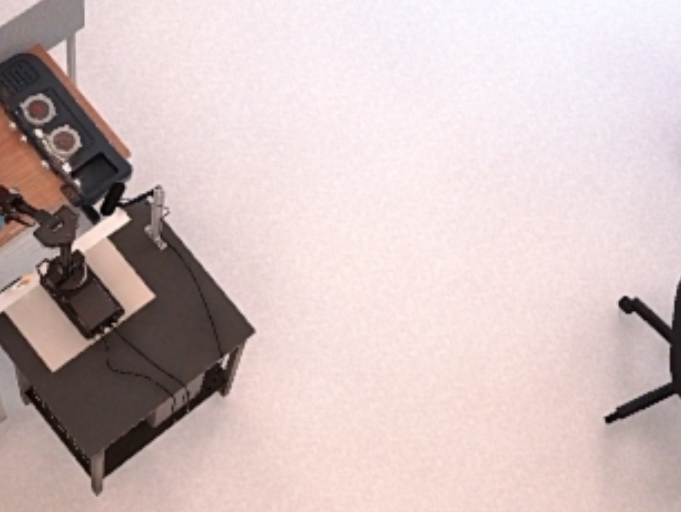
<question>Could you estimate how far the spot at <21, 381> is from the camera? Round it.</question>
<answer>roughly 4.2 m</answer>
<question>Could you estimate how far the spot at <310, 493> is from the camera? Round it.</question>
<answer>roughly 4.5 m</answer>
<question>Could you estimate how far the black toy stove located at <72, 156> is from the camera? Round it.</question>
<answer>roughly 4.0 m</answer>
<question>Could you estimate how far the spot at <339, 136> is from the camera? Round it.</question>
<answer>roughly 4.9 m</answer>
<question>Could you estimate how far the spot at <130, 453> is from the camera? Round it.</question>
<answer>roughly 4.3 m</answer>
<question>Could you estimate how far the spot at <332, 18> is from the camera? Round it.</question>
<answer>roughly 5.0 m</answer>
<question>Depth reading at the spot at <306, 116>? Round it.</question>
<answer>roughly 4.9 m</answer>
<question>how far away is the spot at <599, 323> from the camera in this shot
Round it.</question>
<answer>roughly 4.8 m</answer>
